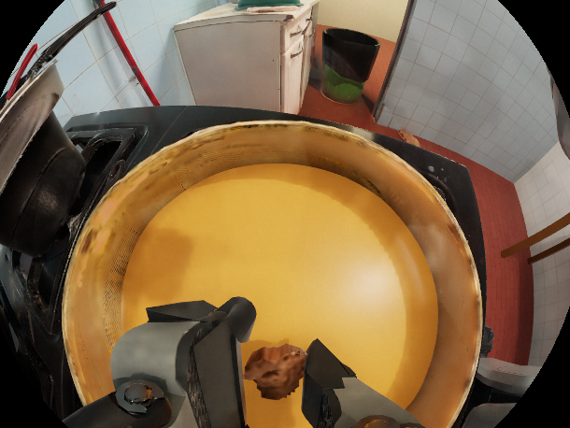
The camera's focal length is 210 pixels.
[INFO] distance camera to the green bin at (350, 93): 142.3 cm
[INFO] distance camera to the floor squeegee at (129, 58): 38.1 cm
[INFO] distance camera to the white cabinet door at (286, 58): 62.6 cm
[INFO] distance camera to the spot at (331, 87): 142.7 cm
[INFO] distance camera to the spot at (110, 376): 5.5 cm
